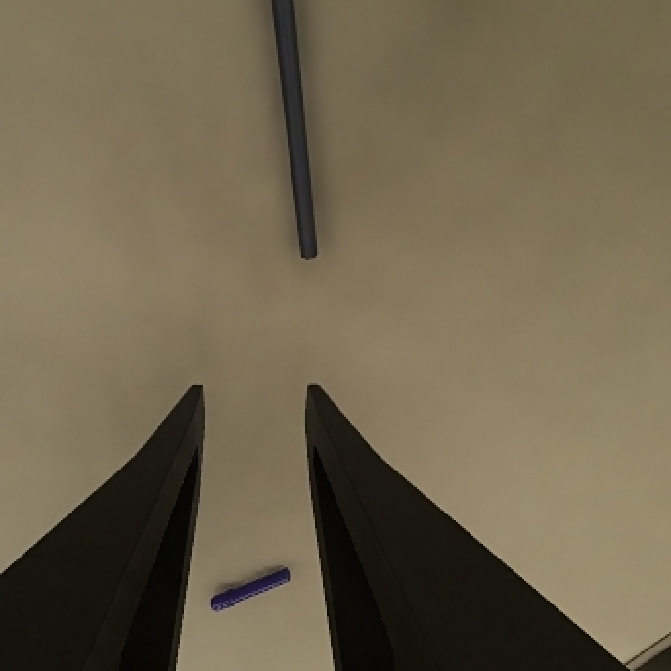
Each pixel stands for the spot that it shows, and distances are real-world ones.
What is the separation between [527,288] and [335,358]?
71 mm

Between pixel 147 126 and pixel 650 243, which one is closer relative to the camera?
pixel 147 126

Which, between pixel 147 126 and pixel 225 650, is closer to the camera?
pixel 147 126

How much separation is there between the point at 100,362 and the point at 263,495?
0.102 m

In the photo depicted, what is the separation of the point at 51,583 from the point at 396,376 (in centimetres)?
13.2

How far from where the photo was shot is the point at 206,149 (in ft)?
0.322

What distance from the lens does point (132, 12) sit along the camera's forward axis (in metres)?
0.075

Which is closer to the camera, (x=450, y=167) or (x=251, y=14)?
(x=251, y=14)

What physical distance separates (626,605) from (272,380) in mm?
282

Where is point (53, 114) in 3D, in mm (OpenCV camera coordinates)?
(-78, -61, 83)

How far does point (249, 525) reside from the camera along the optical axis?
0.690ft

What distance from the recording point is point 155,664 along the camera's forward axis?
0.077 meters

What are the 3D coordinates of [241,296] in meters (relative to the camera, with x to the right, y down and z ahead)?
(-0.036, -0.016, 0.130)

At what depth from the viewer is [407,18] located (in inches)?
3.57

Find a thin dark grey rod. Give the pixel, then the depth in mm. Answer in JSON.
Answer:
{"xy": [308, 233], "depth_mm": 115}

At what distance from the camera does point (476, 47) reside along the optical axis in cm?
9.9

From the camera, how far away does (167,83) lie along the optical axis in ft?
0.281

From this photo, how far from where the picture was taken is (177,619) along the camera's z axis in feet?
0.270
